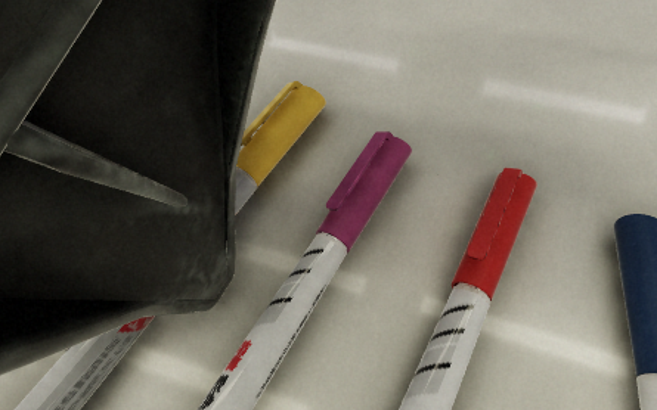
The vector from the yellow pen cap seen at (284, 133) to the blue pen cap seen at (650, 260) has a length of 4.4 inches.
The purple pen cap seen at (365, 186) and the red pen cap seen at (487, 248) sit about 1.5 inches from each other.
The picture puts the red pen cap seen at (487, 248) at a depth of 3.4 inches.
The purple pen cap seen at (365, 186) has a depth from the camera of 4.2 inches.
Between the yellow pen cap seen at (284, 133) and the blue pen cap seen at (650, 260), the greater distance from the camera belongs to the yellow pen cap.
Judging by eye, the surface at (254, 162) is 4.7 inches from the camera.
